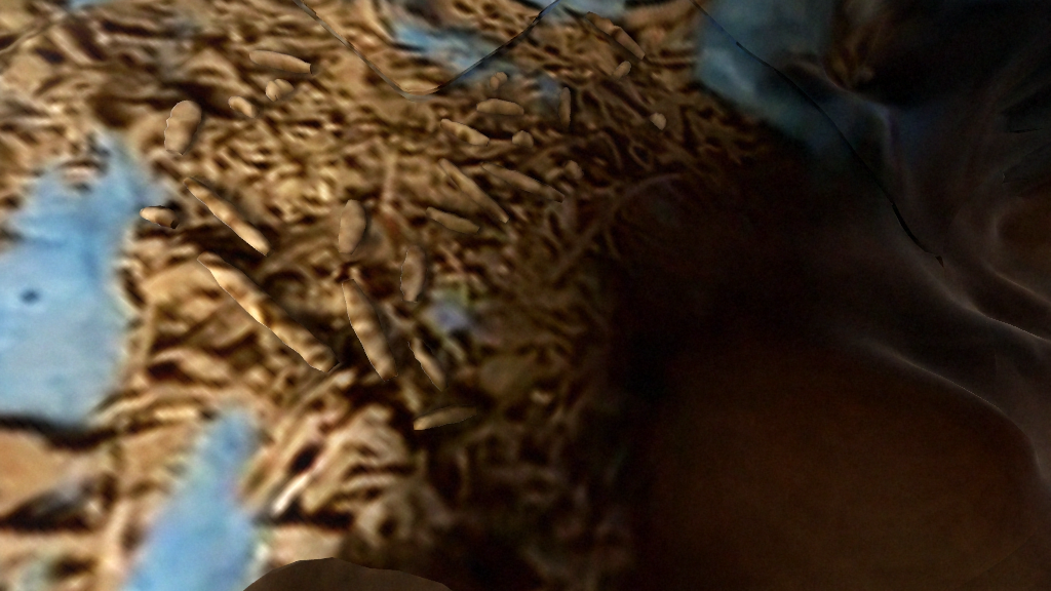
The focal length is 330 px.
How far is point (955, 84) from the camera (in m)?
0.147
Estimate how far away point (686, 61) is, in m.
0.156
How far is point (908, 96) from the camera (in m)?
0.153
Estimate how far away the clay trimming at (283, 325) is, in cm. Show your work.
Physical size: about 4.8 cm
Endpoints: (201, 254), (332, 367)
Size in the image = sqrt((332 - 201)^2 + (367 - 254)^2) = 173 px
Depth = focal length * physical size / size in the image = 330 * 4.8 / 173 = 9.2 cm
